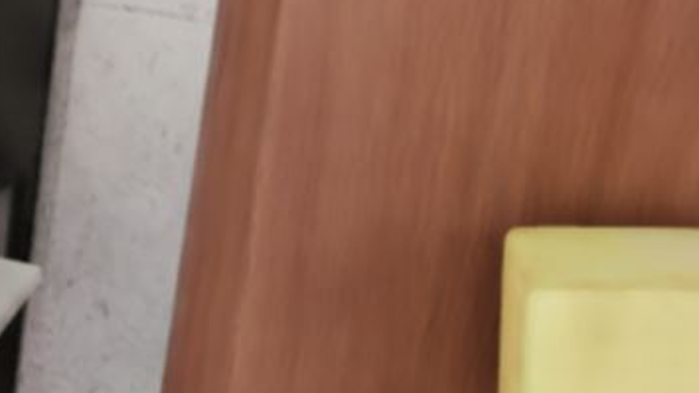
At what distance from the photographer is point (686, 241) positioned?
0.581 ft

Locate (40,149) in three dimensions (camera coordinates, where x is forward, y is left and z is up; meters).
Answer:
(0.897, 0.191, 0.029)

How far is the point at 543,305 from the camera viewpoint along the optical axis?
0.515 feet

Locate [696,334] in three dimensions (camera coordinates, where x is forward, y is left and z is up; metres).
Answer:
(0.158, -0.037, -0.015)

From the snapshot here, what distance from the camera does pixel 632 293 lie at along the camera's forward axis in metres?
0.16

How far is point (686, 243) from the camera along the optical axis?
0.578 feet

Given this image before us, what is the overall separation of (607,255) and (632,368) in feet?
0.06

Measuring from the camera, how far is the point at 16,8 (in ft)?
2.87

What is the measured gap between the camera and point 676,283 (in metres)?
0.16

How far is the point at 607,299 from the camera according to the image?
15.7 cm

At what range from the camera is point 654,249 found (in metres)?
0.17

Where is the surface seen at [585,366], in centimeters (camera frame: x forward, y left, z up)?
(15.8, -2.6, -1.8)

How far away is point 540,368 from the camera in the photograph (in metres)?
0.16
